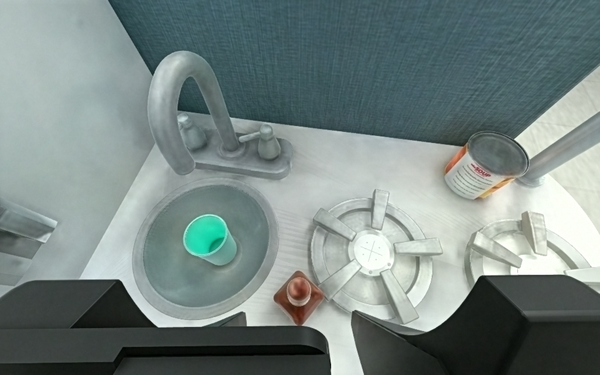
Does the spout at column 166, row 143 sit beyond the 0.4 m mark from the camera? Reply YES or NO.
NO.

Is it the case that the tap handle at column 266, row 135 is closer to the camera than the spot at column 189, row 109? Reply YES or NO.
YES.

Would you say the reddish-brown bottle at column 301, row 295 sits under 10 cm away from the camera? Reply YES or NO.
NO.

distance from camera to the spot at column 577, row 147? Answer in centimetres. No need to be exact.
26

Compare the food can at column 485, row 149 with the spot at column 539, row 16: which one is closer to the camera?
spot at column 539, row 16

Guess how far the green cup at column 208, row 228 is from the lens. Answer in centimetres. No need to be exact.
31

